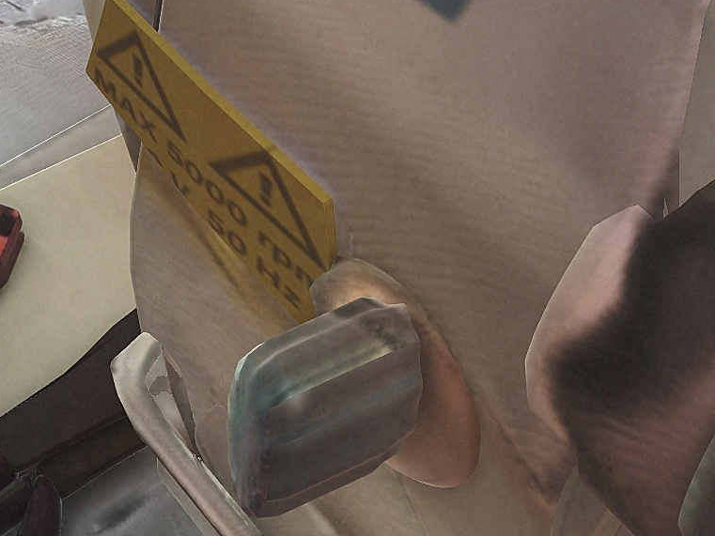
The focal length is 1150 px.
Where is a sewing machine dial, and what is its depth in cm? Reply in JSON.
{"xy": [303, 444], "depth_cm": 15.5}
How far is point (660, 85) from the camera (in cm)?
12.4
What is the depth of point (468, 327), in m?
0.16
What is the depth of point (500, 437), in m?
0.16
